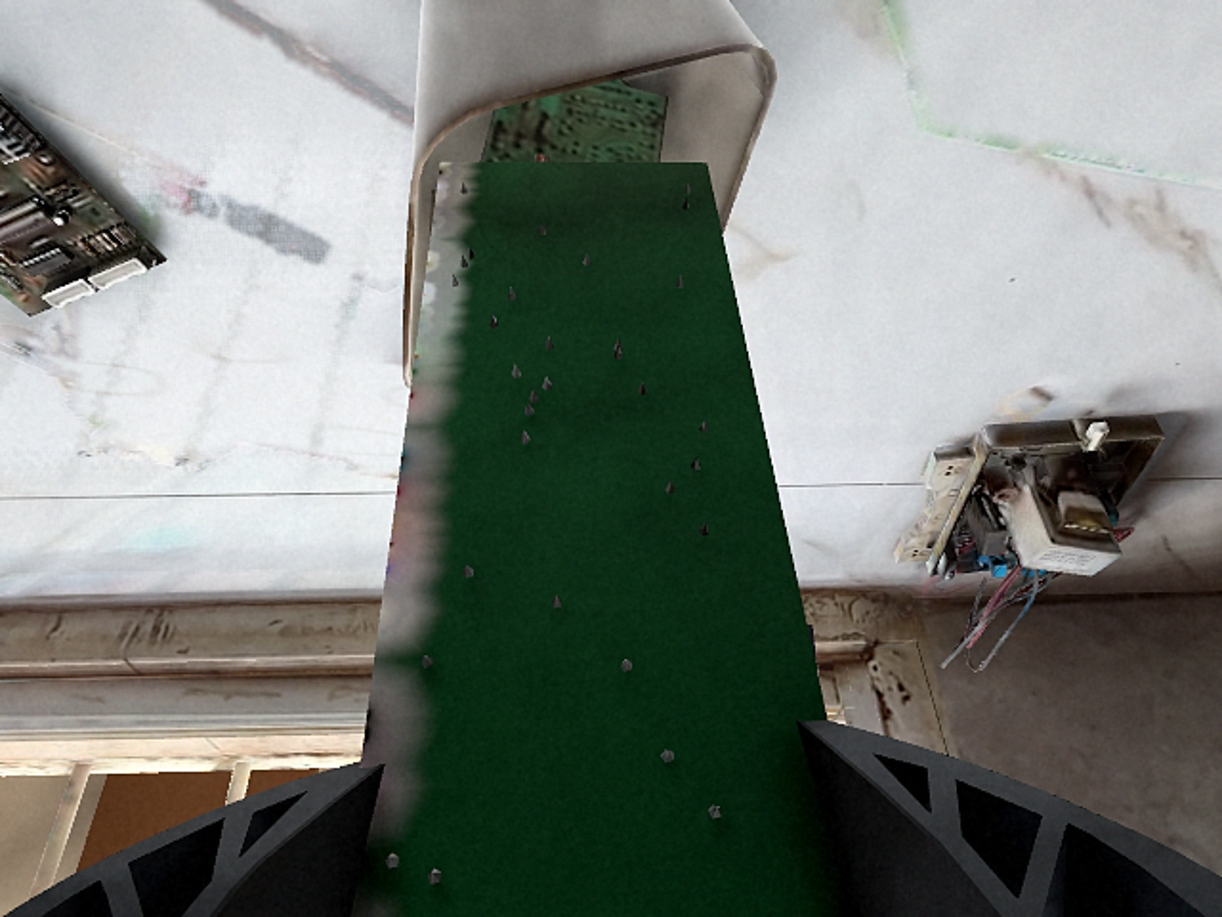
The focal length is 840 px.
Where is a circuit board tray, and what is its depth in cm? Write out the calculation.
Pixel: (1049, 480)
Opposite edges: (971, 447), (1072, 573)
Span in pixels = √((1072 − 971)² + (573 − 447)²) = 161 px
Real span ≈ 7.8 cm
Depth = focal length × real span / span in pixels = 840 × 7.8 / 161 = 40.7 cm
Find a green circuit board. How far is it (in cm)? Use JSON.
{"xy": [646, 652], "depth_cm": 11.9}
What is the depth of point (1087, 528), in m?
0.39
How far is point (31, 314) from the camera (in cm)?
31.4
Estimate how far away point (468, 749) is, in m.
0.11
